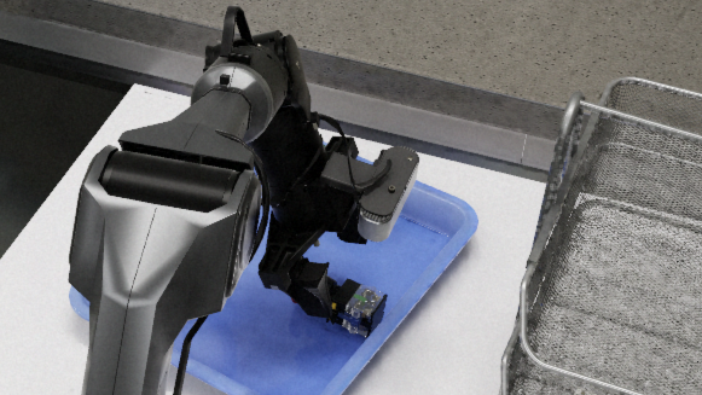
Depth of point (549, 196) from the viewer? (in m) -> I'd estimate 1.06 m.
How far does the camera sit from point (125, 120)? (in m) -> Close to 1.42 m.
Give me the range from the camera to point (224, 294). (in m) -> The camera is 0.78 m from point (224, 294).
At what distance from the camera does point (523, 254) appear? (in m) -> Approximately 1.30 m.
